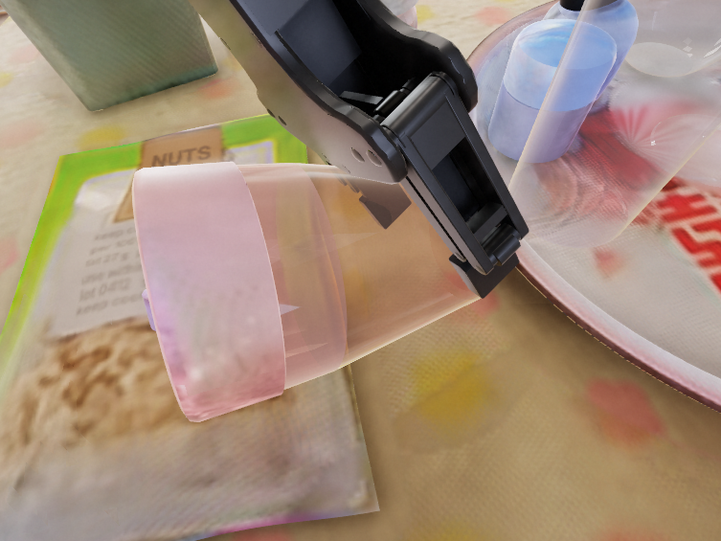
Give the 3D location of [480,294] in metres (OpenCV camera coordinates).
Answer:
(0.040, 0.008, 0.123)

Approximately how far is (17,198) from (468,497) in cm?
30.6

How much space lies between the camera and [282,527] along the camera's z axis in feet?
0.450

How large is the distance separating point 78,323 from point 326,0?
166 millimetres

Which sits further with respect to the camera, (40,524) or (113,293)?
(113,293)

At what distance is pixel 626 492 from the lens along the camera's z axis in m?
0.137

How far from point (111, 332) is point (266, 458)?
86mm

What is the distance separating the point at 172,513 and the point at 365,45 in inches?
6.45

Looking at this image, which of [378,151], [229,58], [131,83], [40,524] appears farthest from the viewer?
[229,58]

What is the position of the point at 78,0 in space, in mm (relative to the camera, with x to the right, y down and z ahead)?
(-172, -165, 224)

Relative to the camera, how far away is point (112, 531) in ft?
0.427

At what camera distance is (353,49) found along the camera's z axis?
3.68 inches

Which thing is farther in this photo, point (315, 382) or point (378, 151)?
point (315, 382)

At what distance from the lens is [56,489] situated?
5.28 inches

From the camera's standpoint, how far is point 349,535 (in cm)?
13.5

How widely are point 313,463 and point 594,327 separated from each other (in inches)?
4.64

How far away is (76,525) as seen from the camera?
131mm

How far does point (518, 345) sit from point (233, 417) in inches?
4.97

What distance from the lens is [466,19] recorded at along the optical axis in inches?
12.43

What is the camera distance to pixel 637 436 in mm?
146

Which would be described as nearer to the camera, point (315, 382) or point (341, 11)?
point (341, 11)

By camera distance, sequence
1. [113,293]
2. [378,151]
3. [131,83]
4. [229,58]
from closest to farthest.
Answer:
[378,151] < [113,293] < [131,83] < [229,58]

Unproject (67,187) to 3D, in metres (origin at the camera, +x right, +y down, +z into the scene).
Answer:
(-0.184, -0.052, 0.231)
